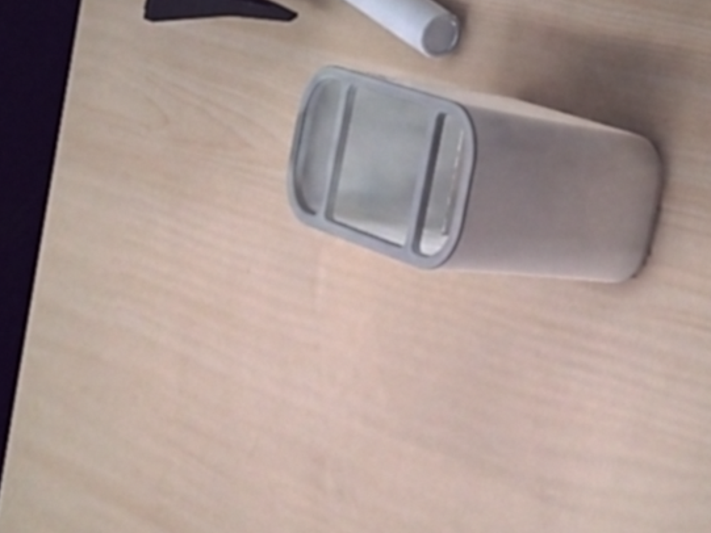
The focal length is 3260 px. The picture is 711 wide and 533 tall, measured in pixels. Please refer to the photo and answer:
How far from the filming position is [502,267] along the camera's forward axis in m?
1.485

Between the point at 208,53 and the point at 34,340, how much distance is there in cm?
24.9

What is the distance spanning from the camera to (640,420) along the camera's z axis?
4.969 ft

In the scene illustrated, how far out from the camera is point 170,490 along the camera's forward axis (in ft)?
6.115

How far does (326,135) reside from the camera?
1.585 m

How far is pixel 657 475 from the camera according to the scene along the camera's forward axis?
1501 millimetres

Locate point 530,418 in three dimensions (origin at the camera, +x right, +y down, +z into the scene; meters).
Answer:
(0.085, 0.074, 1.586)

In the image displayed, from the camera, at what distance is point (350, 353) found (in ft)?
5.649

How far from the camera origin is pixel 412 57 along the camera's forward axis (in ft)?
5.571

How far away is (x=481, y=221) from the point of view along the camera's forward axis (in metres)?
1.461

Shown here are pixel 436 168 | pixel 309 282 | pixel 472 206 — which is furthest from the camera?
pixel 309 282

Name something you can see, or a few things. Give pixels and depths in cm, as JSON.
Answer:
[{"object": "white toothbrush holder", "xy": [458, 160], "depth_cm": 158.1}]

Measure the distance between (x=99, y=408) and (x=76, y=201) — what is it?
13.4 centimetres

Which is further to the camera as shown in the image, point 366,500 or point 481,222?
point 366,500

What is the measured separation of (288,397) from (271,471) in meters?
0.043

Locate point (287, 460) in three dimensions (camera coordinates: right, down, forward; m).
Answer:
(-0.037, 0.105, 1.764)

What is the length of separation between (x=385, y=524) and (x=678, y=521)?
0.775 feet

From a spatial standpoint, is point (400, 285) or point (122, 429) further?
point (122, 429)
